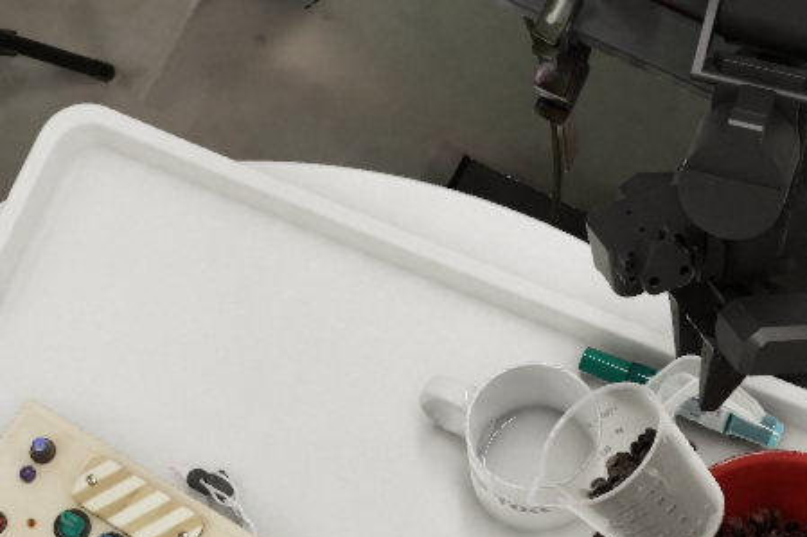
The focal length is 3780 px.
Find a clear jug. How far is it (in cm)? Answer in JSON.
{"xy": [660, 521], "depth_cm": 216.3}
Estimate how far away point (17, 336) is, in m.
2.370
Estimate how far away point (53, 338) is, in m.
2.369
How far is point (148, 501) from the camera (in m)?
2.300
